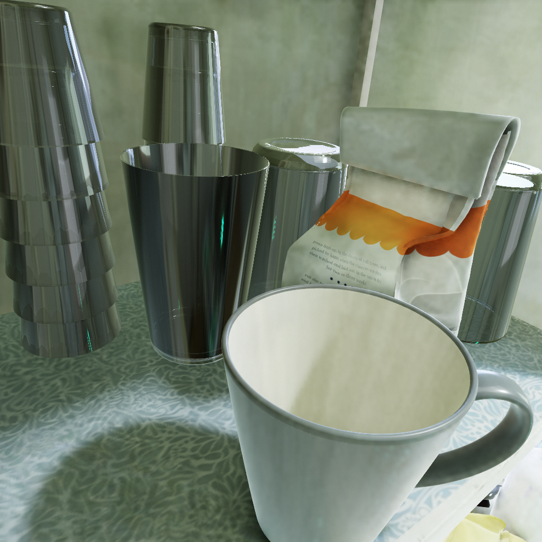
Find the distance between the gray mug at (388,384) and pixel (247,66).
31.1 centimetres.
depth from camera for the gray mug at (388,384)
21.5 centimetres.
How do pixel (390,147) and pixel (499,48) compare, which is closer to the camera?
Pixel (390,147).
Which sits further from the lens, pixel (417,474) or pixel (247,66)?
Pixel (247,66).
